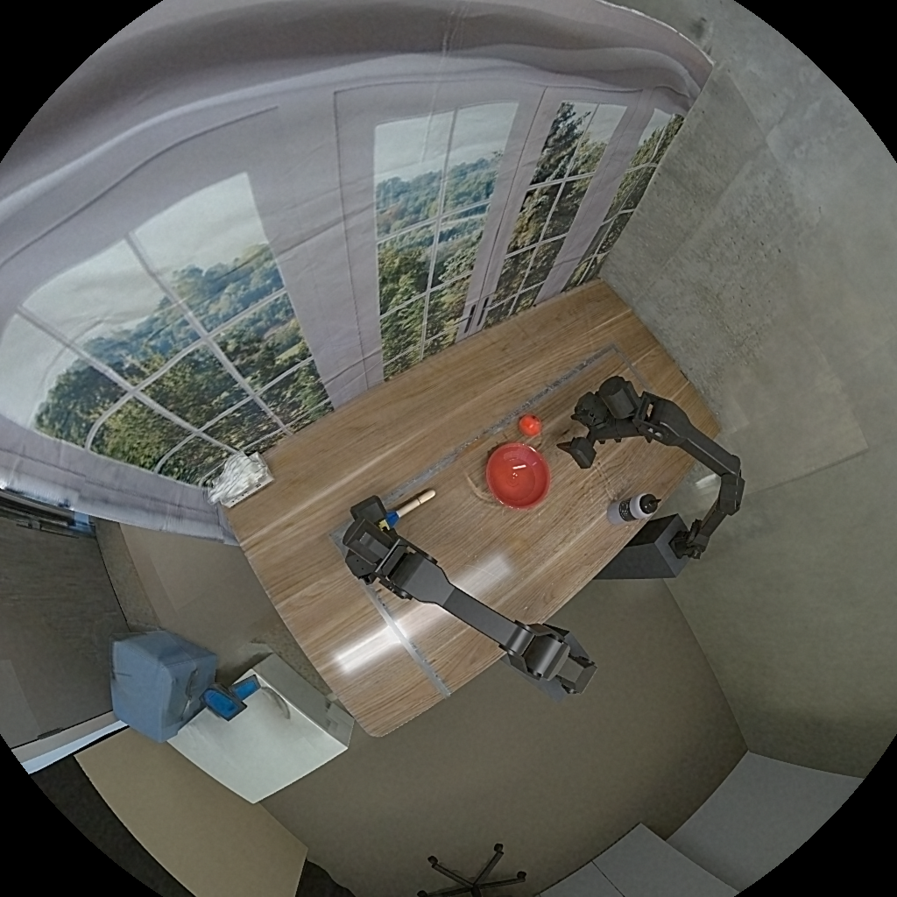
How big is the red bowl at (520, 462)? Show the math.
Physical size ≈ 16.4 cm
Opposite edges: (494, 452), (542, 500)
Apparent size = sqrt((542 - 494)^2 + (500 - 452)^2) = 68 px
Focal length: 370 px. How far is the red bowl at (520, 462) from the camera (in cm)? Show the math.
Depth = focal length * physical size / apparent size = 370 * 16.4 / 68 = 89.2 cm
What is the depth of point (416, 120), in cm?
31.3
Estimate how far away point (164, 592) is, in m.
1.369
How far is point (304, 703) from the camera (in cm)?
116.0
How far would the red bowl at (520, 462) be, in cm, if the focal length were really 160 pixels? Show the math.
Depth = focal length * physical size / apparent size = 160 * 16.4 / 68 = 38.6 cm
